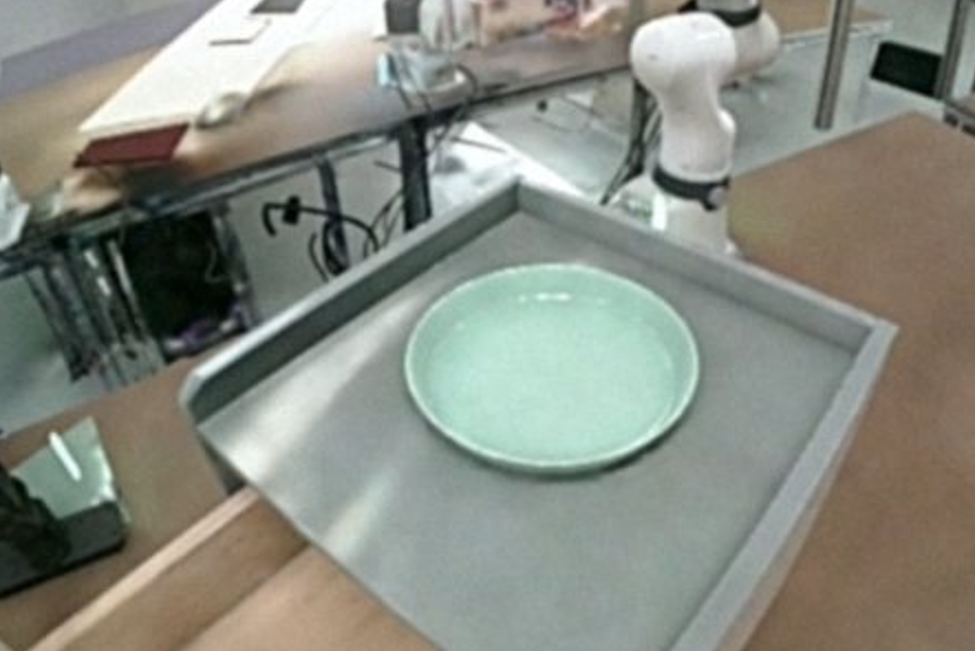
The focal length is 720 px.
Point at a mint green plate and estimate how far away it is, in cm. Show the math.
Position in the image: (530, 360)
Edges: (406, 368), (697, 368)
Apparent span = 697 − 406 = 291 px
True span ≈ 18.5 cm
Depth = focal length × true span ÷ apparent span = 720 × 18.5 ÷ 291 = 45.8 cm
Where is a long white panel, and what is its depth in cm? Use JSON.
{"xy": [239, 69], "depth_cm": 192.3}
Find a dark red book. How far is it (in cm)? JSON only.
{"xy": [109, 153], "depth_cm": 152.6}
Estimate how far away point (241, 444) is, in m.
0.420
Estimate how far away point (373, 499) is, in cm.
38.9
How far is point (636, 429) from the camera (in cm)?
42.3
